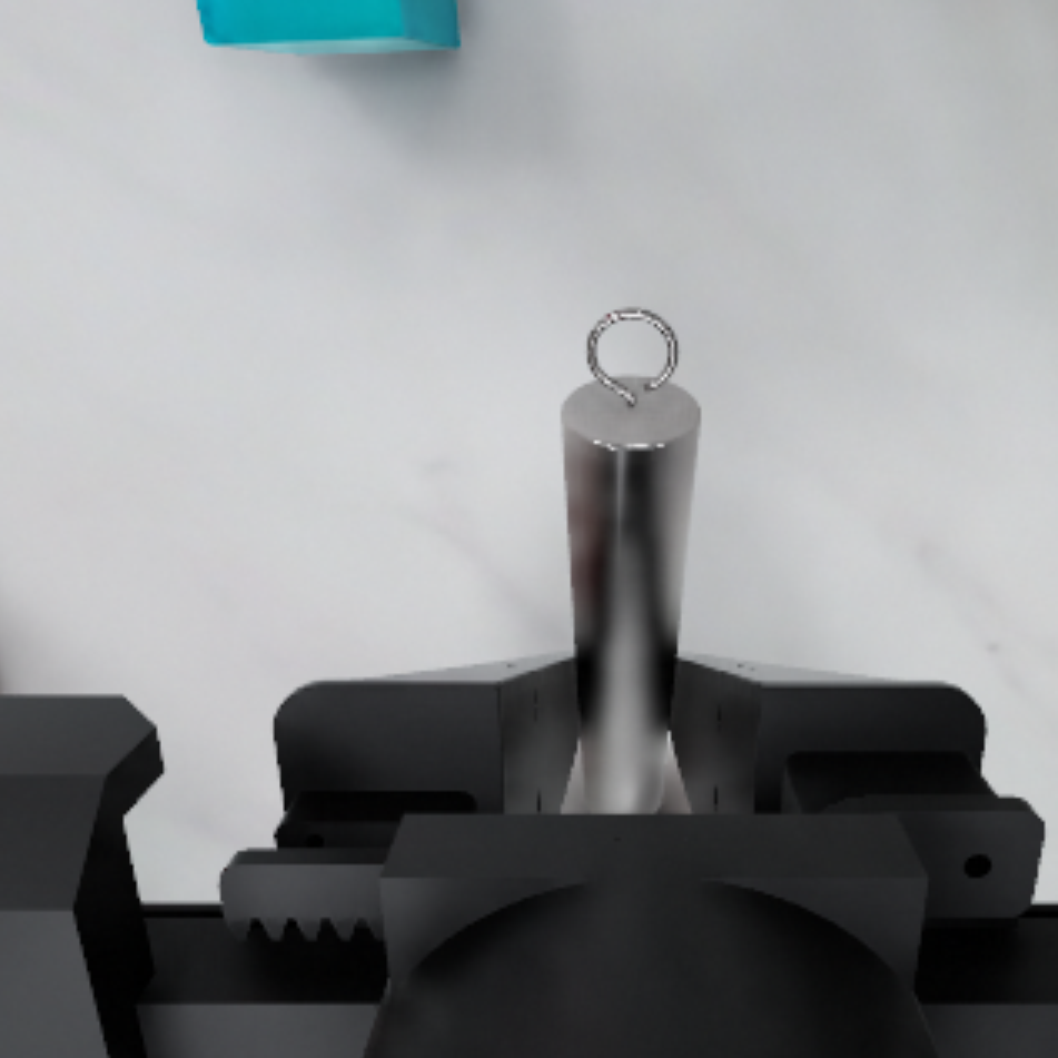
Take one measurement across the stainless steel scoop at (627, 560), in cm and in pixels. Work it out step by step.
Physical span ~ 1.8 cm
Opposite edges: (571, 560), (687, 560)
Apparent span = 687 - 571 = 116 px
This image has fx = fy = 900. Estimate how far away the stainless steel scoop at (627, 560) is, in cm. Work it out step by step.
Distance = focal length * physical span / apparent span = 900 * 1.8 / 116 = 14.0 cm
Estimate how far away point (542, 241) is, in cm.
22.2
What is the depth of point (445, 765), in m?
0.12
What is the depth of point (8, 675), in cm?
30.9
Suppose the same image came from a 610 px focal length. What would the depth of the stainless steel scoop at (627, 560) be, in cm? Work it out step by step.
Distance = focal length * physical span / apparent span = 610 * 1.8 / 116 = 9.5 cm
